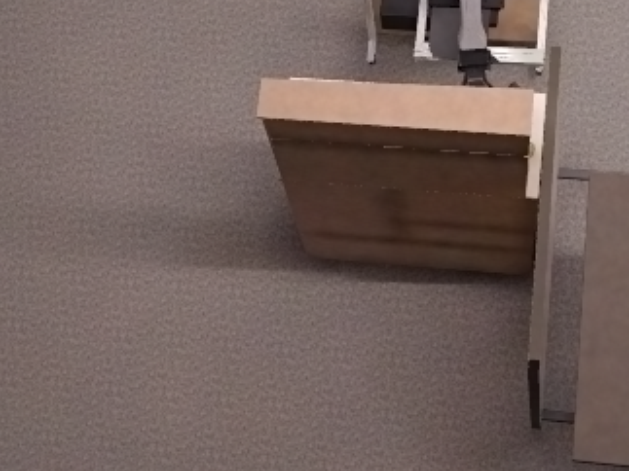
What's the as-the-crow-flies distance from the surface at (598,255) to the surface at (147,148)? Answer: Around 1.55 m.
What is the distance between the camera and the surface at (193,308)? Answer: That's 5.03 m.
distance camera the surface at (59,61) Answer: Looks like 5.31 m.
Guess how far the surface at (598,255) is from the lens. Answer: I'd estimate 4.26 m.
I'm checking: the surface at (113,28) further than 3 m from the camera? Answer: Yes.
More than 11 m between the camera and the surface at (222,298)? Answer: No.
